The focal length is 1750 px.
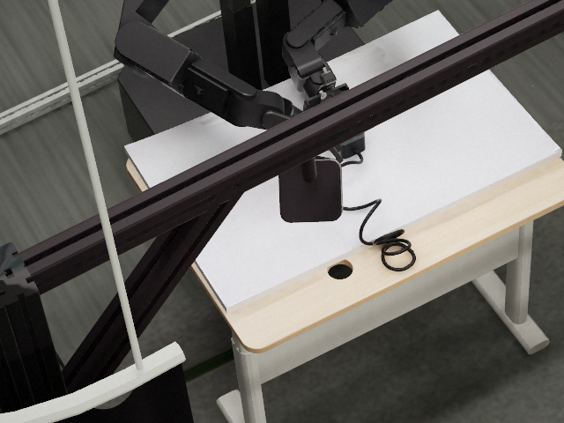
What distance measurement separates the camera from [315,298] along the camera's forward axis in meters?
3.53

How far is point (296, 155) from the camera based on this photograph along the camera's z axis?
203.5 cm

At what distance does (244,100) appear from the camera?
348.0 cm

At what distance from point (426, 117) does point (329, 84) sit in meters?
0.25

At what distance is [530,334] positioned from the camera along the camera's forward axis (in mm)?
4183

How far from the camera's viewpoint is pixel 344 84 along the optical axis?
375.4 cm

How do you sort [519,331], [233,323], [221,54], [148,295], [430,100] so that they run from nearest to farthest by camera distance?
[148,295]
[233,323]
[430,100]
[519,331]
[221,54]

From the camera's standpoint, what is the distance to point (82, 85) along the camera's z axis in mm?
4798

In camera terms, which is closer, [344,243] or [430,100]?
[344,243]

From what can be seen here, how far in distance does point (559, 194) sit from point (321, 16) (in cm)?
64.7

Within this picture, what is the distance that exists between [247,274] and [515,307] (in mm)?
875

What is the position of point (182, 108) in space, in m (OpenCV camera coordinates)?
(-0.251, -0.260, 4.438)

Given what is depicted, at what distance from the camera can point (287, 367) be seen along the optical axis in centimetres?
384.5

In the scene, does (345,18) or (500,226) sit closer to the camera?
(500,226)

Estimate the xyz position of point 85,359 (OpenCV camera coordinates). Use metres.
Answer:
(-0.237, 0.179, 2.115)

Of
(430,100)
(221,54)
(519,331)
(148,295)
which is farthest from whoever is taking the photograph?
(221,54)

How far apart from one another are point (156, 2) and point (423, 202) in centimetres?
69.3

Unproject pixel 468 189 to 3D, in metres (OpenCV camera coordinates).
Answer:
(0.389, -0.047, 3.656)

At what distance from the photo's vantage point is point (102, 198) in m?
1.66

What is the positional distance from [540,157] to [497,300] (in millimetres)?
648

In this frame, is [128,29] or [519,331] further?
[519,331]

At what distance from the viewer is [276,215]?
11.966 feet

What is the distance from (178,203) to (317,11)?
1.91 m
